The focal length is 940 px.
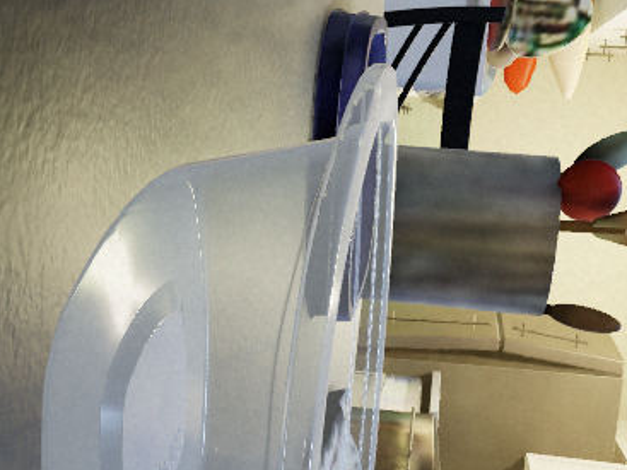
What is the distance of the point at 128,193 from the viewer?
0.211 meters

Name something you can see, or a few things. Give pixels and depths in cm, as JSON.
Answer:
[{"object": "black chair", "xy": [465, 53], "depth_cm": 149.3}, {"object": "blue lunchbox lid", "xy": [332, 76], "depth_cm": 49.5}, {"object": "clear lunchbox", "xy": [200, 428], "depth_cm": 15.5}]

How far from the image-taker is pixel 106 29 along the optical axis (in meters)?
0.190

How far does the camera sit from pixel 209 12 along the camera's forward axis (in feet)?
0.879

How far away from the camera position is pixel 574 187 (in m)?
0.720

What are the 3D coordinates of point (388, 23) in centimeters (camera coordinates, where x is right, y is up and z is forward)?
(11.3, 31.8, 143.3)

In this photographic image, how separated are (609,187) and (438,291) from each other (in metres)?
0.152

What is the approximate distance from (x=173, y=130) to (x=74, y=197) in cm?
6.6

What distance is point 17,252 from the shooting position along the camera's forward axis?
0.157 meters

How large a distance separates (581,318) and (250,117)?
488 millimetres

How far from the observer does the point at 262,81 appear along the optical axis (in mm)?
351

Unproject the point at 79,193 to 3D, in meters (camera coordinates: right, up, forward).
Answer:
(-0.046, 0.008, 0.182)

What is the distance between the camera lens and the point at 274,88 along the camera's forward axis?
0.376m

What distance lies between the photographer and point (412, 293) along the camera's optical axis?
759mm

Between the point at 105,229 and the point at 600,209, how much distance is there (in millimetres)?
600
